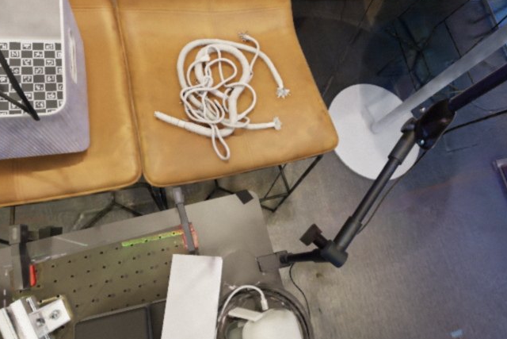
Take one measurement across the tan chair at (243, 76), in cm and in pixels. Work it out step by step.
Physical size: about 43.5 cm
Endpoints: (129, 95), (308, 66)
Size in pixels = sqrt((308 - 129)^2 + (95 - 66)^2) = 181 px
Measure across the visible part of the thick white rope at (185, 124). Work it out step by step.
Physical size: about 12.1 cm
Endpoints: (154, 115), (211, 133)
Size in pixels = sqrt((211 - 154)^2 + (133 - 115)^2) = 60 px
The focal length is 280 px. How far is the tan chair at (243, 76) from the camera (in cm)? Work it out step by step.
Depth = focal length * physical size / size in pixels = 280 * 43.5 / 181 = 67.3 cm
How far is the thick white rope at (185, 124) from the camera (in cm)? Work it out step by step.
Depth = focal length * physical size / size in pixels = 280 * 12.1 / 60 = 56.5 cm
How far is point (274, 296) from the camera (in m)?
0.547
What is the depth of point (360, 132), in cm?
158.0
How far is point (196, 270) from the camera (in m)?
0.498
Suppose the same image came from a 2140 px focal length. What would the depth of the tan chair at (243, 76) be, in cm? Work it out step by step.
Depth = focal length * physical size / size in pixels = 2140 * 43.5 / 181 = 514.3 cm
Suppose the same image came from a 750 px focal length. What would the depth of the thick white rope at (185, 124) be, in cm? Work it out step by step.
Depth = focal length * physical size / size in pixels = 750 * 12.1 / 60 = 151.2 cm
